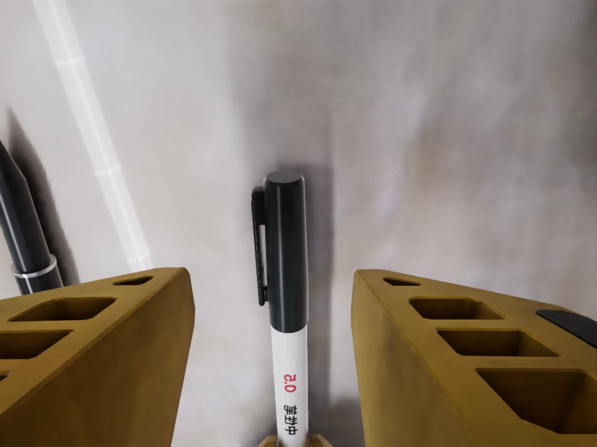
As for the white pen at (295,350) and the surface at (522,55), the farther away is the white pen at (295,350).
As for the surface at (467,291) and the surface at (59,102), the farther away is the surface at (59,102).
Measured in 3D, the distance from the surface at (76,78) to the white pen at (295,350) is 87 millimeters.
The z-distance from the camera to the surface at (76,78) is 98 millimeters.
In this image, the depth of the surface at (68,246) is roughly 120 millimeters.
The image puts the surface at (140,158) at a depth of 107 millimeters.
